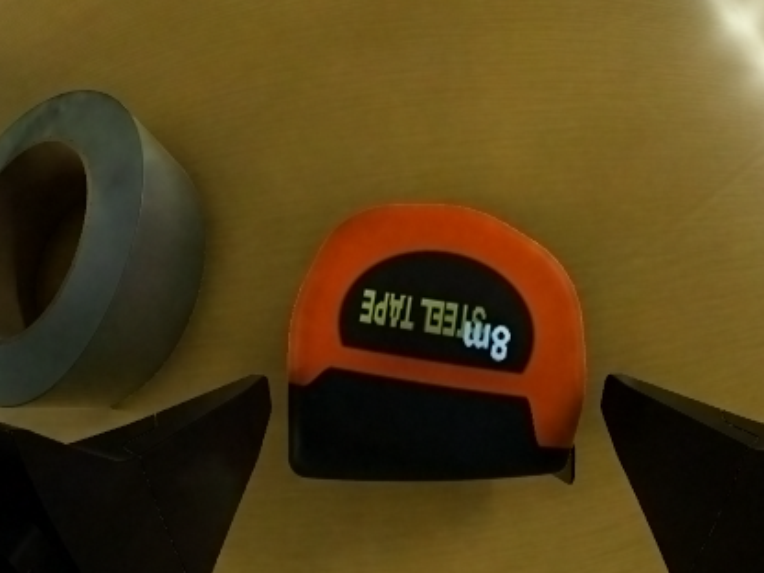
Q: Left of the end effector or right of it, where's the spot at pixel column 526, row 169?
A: Right for the spot at pixel column 526, row 169.
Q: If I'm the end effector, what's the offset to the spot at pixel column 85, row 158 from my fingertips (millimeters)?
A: You'd move 120 millimetres left, 66 millimetres up and 31 millimetres forward.
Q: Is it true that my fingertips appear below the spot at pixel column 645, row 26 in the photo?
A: Yes.
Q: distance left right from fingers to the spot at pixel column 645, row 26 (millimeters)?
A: About 122 millimetres right.
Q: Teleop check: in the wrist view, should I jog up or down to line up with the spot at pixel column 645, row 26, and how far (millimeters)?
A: 145 millimetres up in the wrist view.
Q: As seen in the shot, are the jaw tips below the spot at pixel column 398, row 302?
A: Yes.
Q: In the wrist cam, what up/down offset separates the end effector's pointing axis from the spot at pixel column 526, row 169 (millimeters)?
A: Jog 56 millimetres up.
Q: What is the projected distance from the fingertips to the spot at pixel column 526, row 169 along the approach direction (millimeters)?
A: I'd say 82 millimetres.
